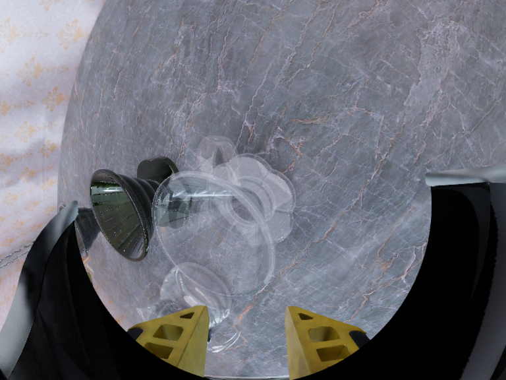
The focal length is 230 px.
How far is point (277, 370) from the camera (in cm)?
33.0
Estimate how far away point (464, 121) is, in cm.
12.0
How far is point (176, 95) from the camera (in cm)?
22.1
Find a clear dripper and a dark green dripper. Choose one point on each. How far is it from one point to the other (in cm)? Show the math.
Clear dripper: pixel (208, 221), depth ≈ 20.4 cm
Dark green dripper: pixel (124, 227), depth ≈ 24.1 cm
Gap across the image ≈ 11.6 cm
Depth gap = 24.1 - 20.4 = 3.7 cm
Total distance = √(gap across the image² + depth gap²) = √(11.6² + 3.7²) = 12.2 cm
